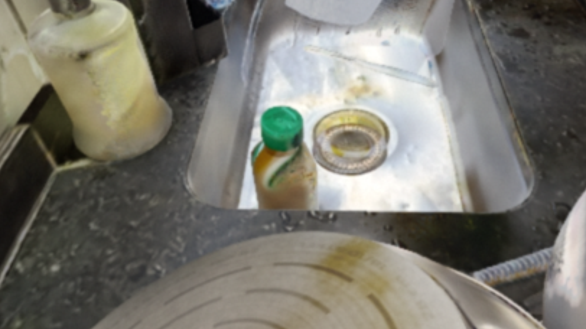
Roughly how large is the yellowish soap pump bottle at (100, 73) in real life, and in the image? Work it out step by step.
True size ≈ 12.2 cm
Edges: (73, 14), (138, 154)
Apparent size = √((138 - 73)² + (154 - 14)²) = 154 px
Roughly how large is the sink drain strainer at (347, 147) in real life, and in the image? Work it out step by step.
True size ≈ 8.8 cm
Edges: (314, 147), (386, 147)
Apparent size = 386 - 314 = 72 px
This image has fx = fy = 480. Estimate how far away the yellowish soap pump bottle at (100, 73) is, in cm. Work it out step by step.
Distance from the camera = focal length · true size / apparent size = 480 · 12.2 / 154 = 38.0 cm
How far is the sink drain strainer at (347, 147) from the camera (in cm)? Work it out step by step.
Distance from the camera = focal length · true size / apparent size = 480 · 8.8 / 72 = 58.7 cm
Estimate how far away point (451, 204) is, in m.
0.530
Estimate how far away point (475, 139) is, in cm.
54.4
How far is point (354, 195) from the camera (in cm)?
54.4
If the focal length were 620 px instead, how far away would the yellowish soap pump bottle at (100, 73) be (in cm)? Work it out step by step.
Distance from the camera = focal length · true size / apparent size = 620 · 12.2 / 154 = 49.1 cm
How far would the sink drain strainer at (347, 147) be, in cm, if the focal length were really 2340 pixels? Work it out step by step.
Distance from the camera = focal length · true size / apparent size = 2340 · 8.8 / 72 = 286.0 cm
